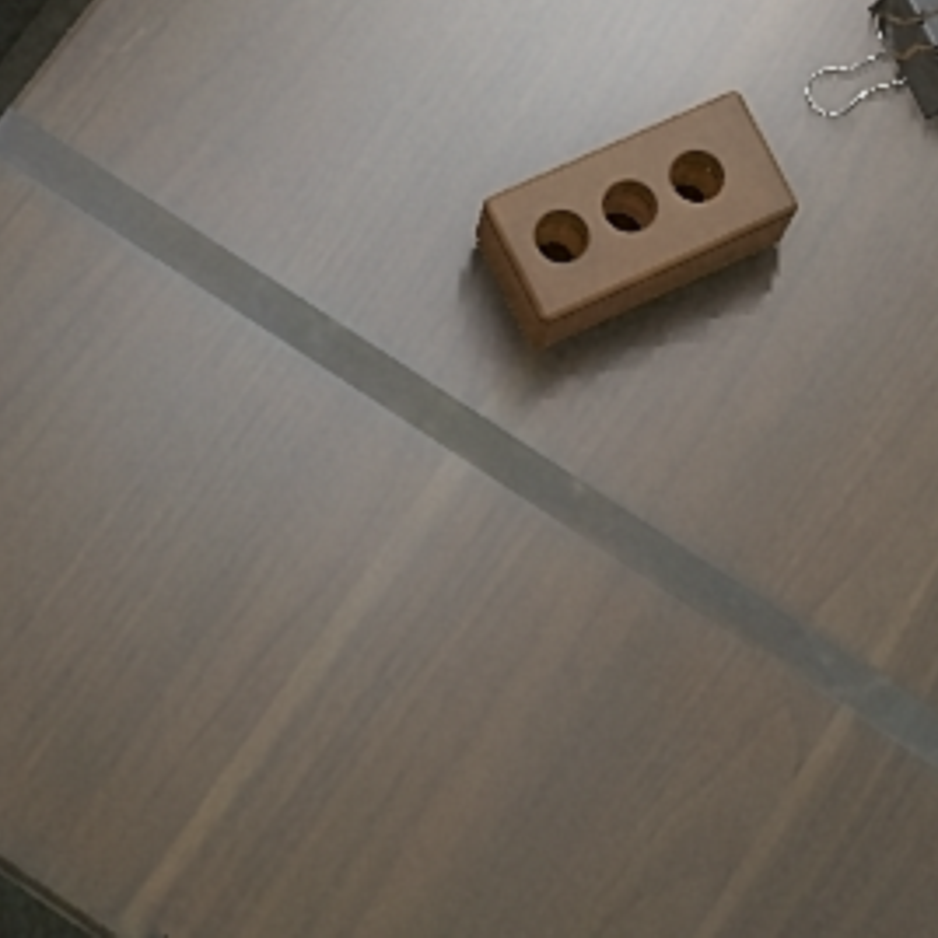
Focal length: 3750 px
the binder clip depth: 1.5 metres.
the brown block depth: 1.4 metres.
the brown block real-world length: 0.1 metres.
